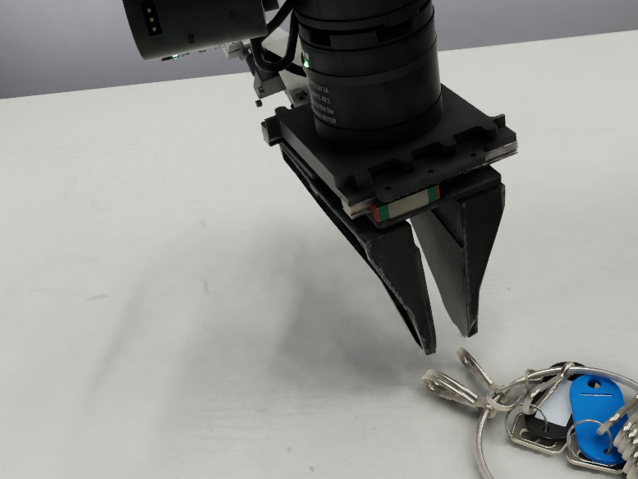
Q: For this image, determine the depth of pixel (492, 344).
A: Approx. 0.475 meters.
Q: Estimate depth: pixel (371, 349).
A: Approx. 0.486 meters.
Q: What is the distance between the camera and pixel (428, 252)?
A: Approx. 0.458 meters.
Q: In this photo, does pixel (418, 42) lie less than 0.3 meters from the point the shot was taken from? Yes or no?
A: No.
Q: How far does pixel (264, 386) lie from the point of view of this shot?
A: Approx. 0.477 meters.
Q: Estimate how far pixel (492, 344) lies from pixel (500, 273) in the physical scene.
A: Approx. 0.057 meters.
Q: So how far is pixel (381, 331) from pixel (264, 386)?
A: Approx. 0.068 meters.
